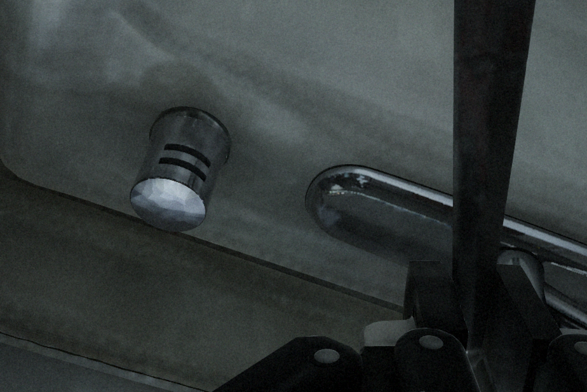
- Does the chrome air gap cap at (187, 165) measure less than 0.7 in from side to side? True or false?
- False.
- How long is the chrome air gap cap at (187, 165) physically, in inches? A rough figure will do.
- Best guess, 3 in.
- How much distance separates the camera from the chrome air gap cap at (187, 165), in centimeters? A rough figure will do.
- 37 cm.
